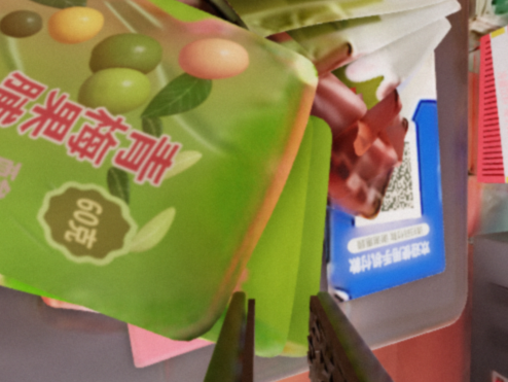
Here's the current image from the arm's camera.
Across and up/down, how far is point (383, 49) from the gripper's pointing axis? 0.065 meters right, 0.122 meters up
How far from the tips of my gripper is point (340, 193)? 0.093 meters
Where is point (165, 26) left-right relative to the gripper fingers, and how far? 0.039 meters left
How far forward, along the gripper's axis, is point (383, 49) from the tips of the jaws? 0.075 meters
